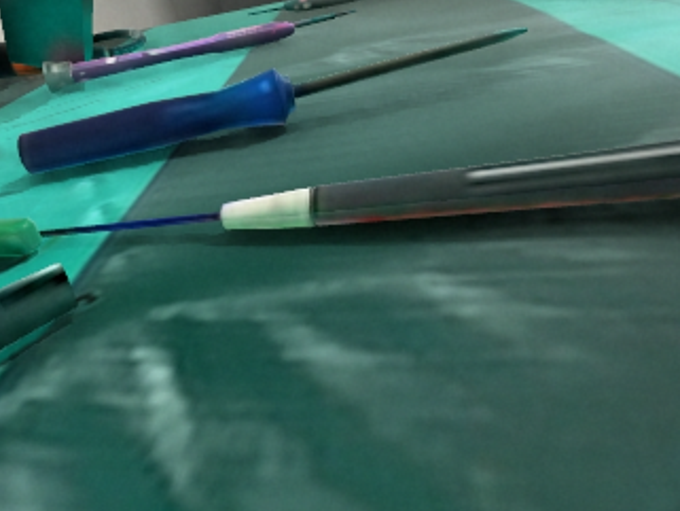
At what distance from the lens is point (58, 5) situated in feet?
0.575

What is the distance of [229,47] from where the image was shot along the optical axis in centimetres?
20.4

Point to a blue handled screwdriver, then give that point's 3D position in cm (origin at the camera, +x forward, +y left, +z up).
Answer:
[85, 145], at (10.6, 5.2, 2.2)

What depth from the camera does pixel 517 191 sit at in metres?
0.068

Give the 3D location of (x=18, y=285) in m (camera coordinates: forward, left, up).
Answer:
(0.055, 0.035, -0.003)

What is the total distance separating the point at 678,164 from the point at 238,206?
0.157 ft

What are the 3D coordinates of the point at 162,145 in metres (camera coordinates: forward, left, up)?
(0.110, 0.038, 0.023)

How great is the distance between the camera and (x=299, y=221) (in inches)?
2.84

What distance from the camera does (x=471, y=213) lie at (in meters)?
0.070

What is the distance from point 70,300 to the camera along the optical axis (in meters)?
0.061

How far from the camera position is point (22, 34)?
0.598ft

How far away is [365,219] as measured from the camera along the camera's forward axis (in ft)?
0.235
